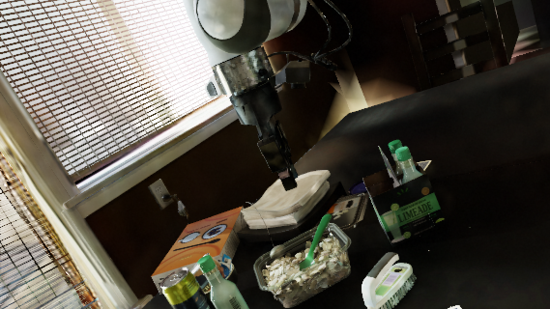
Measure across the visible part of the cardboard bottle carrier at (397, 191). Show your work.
Physical size ≈ 11.2 cm
Endpoints: (372, 202), (429, 179)
Apparent size = √((429 − 372)² + (202 − 179)²) = 61 px
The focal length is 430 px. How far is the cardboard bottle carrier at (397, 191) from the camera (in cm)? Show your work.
Depth = focal length × physical size ÷ apparent size = 430 × 11.2 ÷ 61 = 79.0 cm
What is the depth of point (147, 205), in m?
1.722
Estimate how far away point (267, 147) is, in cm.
64.6
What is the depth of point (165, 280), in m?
0.763
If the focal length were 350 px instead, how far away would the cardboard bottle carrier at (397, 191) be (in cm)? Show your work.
Depth = focal length × physical size ÷ apparent size = 350 × 11.2 ÷ 61 = 64.3 cm
